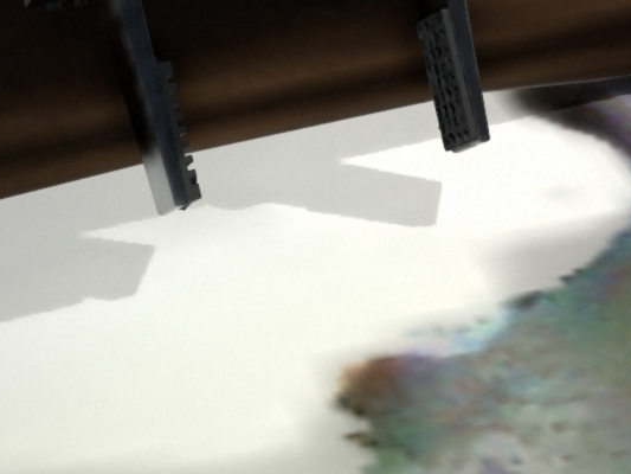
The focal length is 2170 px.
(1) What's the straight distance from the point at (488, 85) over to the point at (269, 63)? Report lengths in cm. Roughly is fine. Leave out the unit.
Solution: 7
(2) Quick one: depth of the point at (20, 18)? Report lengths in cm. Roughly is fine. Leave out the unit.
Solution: 63
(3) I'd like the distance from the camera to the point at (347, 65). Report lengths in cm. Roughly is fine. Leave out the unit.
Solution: 63
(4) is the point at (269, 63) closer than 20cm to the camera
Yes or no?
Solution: no
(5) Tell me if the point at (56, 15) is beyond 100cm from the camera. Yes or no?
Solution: no
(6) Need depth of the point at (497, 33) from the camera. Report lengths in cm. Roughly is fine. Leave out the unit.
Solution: 65
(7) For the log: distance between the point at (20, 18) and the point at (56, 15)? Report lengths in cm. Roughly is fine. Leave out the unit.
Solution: 1
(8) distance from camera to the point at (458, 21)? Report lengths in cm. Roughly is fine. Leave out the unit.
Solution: 61
